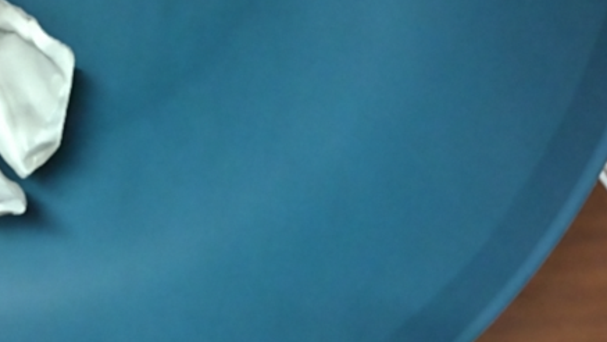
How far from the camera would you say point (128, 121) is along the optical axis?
251 mm

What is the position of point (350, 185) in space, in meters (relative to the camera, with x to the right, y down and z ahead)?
(0.007, 0.002, 0.243)

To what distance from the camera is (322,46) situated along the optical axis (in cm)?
24.3

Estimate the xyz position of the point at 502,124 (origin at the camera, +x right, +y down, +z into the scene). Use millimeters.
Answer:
(28, -6, 221)

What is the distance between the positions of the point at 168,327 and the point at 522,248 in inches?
2.58

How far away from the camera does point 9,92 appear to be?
0.233 m

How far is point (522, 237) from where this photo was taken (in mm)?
211

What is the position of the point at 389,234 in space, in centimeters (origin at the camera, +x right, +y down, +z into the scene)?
(1.3, 0.9, 23.4)

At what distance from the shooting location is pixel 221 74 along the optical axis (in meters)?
0.247

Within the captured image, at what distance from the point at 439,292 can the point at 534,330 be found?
6.6 centimetres

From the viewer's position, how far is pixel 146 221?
25.5cm

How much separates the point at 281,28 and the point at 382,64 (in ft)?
0.055

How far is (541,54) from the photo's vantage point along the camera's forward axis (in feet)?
0.707

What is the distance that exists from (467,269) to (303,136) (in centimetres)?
4.1

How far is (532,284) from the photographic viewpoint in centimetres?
27.8

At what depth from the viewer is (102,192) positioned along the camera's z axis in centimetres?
25.5

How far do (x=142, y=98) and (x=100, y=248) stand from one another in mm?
27
